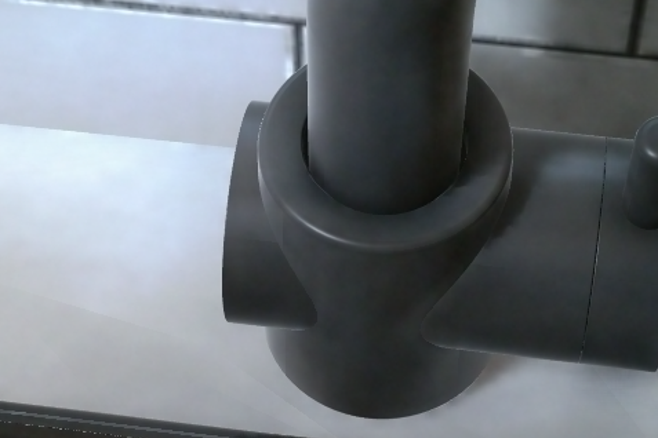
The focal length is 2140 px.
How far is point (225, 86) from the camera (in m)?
0.33
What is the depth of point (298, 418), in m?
0.32
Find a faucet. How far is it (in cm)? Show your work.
Pixel: (530, 278)
Edges: (225, 223), (594, 260)
Apparent size = √((594 - 225)² + (260 - 223)²) = 371 px
Actual size ≈ 5.0 cm
Depth = focal length · actual size / apparent size = 2140 · 5.0 / 371 = 28.8 cm
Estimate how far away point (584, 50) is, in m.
0.31
